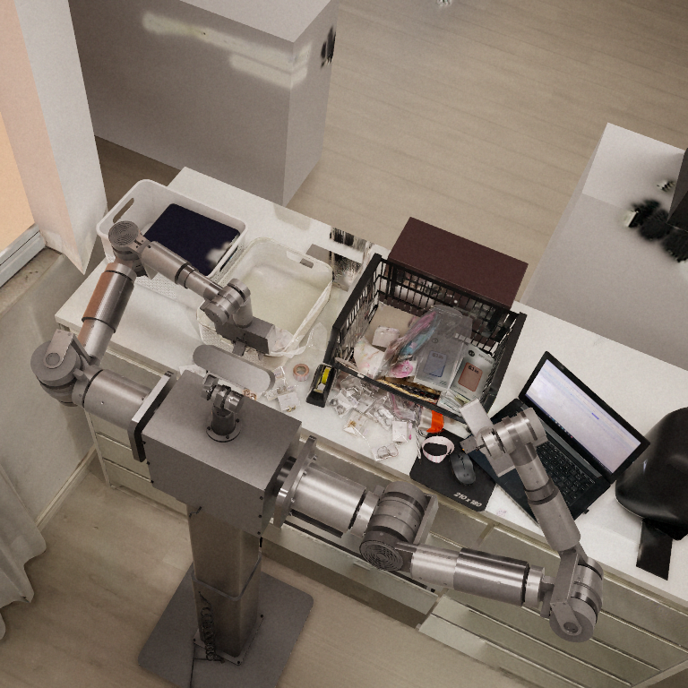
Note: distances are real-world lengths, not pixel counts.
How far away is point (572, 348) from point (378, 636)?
1342 millimetres

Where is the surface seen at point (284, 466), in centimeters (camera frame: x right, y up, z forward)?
(-12.1, -24.9, 154.9)

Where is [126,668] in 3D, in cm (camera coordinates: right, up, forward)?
(-77.0, -115.0, 269.9)

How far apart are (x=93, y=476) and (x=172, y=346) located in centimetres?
120.5

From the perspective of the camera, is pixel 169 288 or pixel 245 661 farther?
pixel 245 661

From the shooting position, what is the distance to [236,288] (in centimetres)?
172.6

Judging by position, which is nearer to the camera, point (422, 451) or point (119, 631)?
point (422, 451)

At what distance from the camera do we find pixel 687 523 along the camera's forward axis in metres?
1.994

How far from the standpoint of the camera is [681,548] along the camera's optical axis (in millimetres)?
1976

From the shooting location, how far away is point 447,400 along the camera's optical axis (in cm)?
202.7

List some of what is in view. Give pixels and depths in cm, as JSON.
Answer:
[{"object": "drawer", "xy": [453, 528], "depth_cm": 212.8}, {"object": "black plastic basket", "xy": [502, 349], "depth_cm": 202.4}]

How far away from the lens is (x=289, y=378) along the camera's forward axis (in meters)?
2.135

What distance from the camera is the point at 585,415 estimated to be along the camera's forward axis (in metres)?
1.983

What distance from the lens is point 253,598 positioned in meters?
2.432

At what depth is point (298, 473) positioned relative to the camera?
1518mm

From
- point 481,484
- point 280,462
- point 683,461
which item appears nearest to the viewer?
point 280,462

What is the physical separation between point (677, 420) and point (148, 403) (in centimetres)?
129.2

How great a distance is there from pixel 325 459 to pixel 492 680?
1.294m
